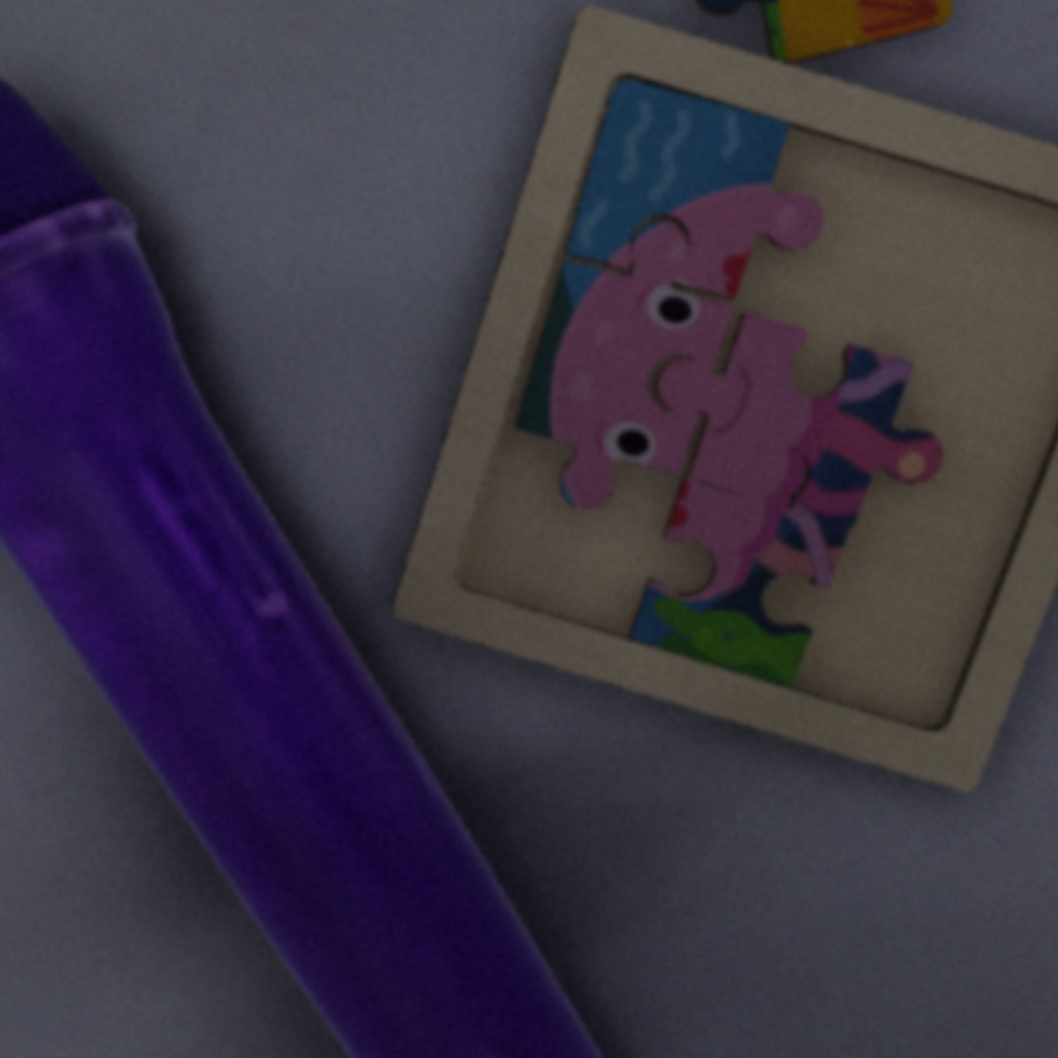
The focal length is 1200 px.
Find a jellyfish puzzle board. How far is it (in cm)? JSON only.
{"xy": [961, 278], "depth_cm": 20.4}
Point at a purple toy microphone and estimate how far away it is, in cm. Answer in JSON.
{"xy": [113, 488], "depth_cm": 17.5}
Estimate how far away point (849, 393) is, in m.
0.205
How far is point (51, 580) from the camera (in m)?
0.181
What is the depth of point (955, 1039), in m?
0.226
